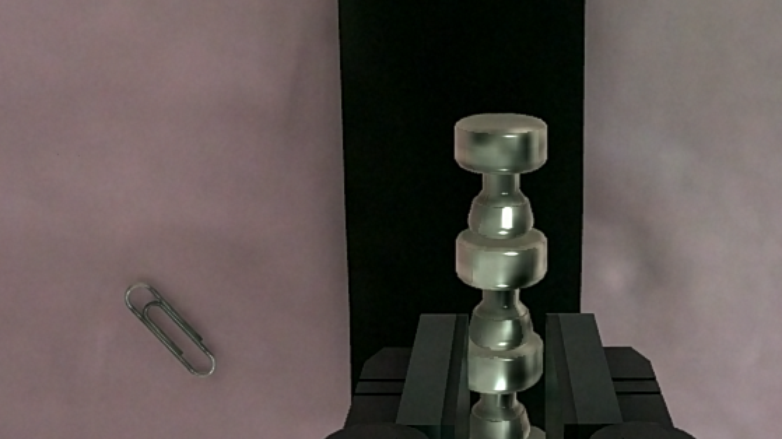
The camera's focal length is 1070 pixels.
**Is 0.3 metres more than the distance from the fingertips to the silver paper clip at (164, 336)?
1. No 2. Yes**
2

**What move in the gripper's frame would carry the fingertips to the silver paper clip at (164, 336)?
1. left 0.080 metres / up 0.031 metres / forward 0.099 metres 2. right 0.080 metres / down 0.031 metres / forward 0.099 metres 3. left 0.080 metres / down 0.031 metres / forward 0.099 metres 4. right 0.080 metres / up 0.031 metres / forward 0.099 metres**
3

